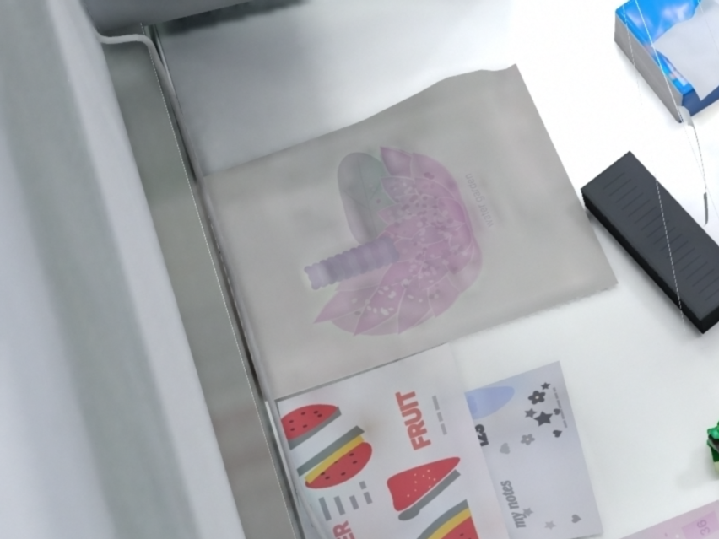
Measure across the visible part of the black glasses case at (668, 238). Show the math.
True span ≈ 5.8 cm
Endpoints: (640, 265), (692, 217)
Span in the image = √((692 − 640)² + (265 − 217)²) = 71 px
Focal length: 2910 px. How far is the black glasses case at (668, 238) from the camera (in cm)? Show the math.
Depth = focal length × true span ÷ span in the image = 2910 × 5.8 ÷ 71 = 237.7 cm
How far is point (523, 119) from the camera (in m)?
2.438
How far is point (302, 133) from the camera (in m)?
2.473
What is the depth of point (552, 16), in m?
2.478
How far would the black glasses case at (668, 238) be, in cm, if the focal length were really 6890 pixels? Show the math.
Depth = focal length × true span ÷ span in the image = 6890 × 5.8 ÷ 71 = 562.8 cm
